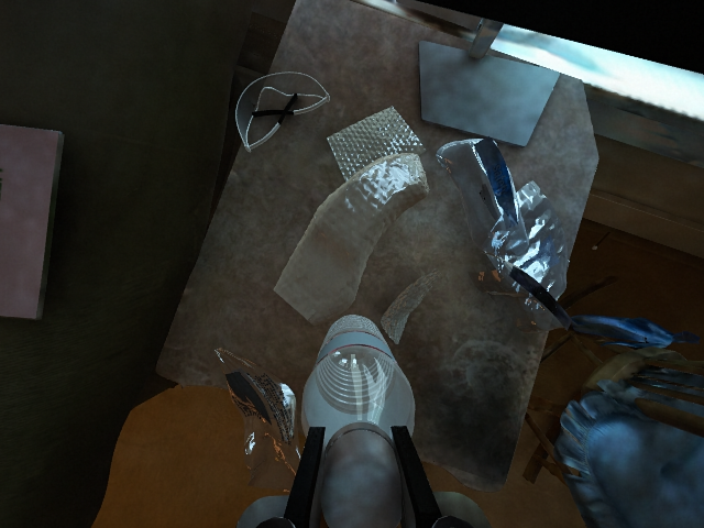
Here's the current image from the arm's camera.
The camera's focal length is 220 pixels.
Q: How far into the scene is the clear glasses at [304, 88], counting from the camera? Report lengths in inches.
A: Roughly 13.1 in.
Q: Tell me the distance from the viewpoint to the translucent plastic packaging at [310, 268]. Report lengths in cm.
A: Roughly 30.4 cm.
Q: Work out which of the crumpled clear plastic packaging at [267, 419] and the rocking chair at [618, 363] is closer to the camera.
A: The crumpled clear plastic packaging.
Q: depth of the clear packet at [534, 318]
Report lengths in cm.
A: Roughly 28.9 cm.
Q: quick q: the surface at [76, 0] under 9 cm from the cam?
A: No.
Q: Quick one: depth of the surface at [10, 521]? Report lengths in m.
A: Roughly 0.220 m.
